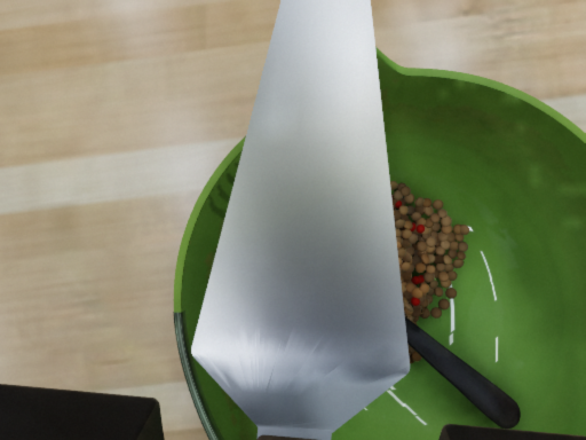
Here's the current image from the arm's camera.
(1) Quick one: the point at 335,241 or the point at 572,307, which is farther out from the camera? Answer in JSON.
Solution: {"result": "point at 572,307"}
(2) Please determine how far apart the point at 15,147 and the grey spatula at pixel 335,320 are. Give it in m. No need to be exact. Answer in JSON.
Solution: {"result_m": 0.24}
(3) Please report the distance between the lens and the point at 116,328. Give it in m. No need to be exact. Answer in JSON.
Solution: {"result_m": 0.28}
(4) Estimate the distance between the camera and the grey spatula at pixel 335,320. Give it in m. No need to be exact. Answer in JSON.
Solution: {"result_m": 0.14}
